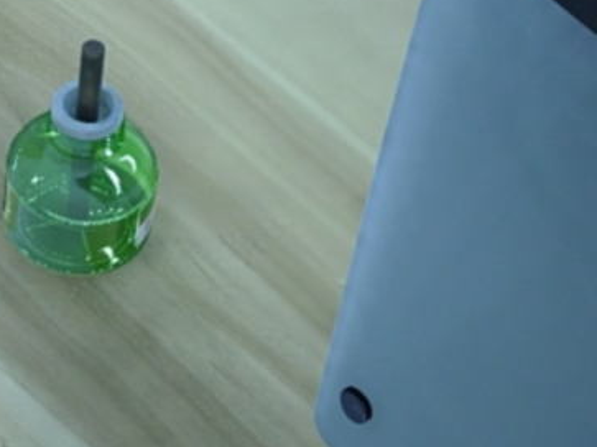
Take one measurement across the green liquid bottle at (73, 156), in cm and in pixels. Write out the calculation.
Real size ≈ 4.4 cm
Edge pixels: (6, 154), (155, 160)
Size in pixels = √((155 - 6)² + (160 - 154)²) = 149 px
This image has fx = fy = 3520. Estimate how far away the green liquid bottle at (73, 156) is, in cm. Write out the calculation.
Depth = focal length × real size / size in pixels = 3520 × 4.4 / 149 = 103.9 cm
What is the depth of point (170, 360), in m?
1.031
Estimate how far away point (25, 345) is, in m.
1.031
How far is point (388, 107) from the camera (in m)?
1.102
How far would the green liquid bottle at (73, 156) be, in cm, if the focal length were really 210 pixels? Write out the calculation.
Depth = focal length × real size / size in pixels = 210 × 4.4 / 149 = 6.2 cm
